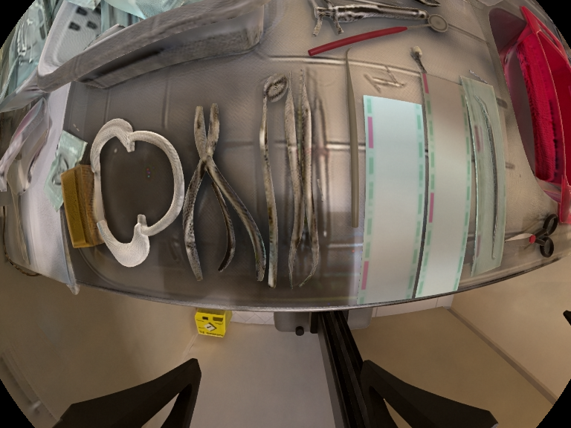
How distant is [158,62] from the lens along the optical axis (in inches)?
4.91

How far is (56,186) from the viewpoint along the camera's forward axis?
0.467 feet

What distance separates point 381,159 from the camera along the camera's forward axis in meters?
0.145

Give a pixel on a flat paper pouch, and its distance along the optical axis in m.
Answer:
(446,128), 0.141 m

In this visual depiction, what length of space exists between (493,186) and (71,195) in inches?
14.58

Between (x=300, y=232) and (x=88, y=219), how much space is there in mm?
168

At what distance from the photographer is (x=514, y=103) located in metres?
0.250

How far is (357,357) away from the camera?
55.2 centimetres

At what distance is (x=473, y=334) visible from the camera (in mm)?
799

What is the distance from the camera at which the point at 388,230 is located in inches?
5.97

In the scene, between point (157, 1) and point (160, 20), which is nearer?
point (160, 20)

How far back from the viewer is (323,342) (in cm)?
69.2

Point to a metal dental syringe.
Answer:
(364,10)

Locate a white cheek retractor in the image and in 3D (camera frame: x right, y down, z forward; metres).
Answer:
[126,253], at (-0.125, 0.031, 0.146)

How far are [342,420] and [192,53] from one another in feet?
2.158

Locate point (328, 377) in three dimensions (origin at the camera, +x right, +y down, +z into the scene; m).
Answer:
(0.131, 0.500, 0.563)

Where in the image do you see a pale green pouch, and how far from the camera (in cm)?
(490, 122), 13.5 cm

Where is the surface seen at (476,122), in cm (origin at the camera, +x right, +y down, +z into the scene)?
(16.8, -8.0, 13.9)

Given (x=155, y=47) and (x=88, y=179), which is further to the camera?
(x=88, y=179)

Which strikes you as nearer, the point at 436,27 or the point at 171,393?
the point at 171,393

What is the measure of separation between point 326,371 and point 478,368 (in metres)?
0.735
